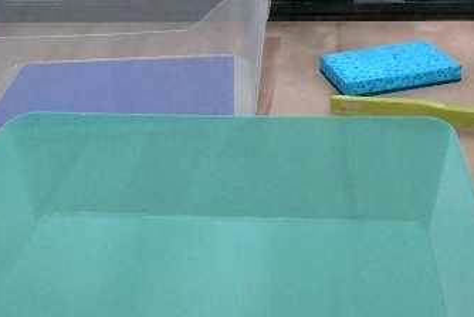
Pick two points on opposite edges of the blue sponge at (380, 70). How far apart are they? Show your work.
Real size ≈ 10.8 cm
Opposite edges: (326, 78), (453, 60)
Apparent size = sqrt((453 - 326)^2 + (78 - 60)^2) = 128 px
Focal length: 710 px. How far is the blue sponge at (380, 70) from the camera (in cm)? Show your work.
Distance from the camera = focal length * real size / apparent size = 710 * 10.8 / 128 = 59.9 cm
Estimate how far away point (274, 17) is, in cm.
74.1
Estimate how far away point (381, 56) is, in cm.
61.0
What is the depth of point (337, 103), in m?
0.543
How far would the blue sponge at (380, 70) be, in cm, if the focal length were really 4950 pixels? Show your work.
Distance from the camera = focal length * real size / apparent size = 4950 * 10.8 / 128 = 417.7 cm
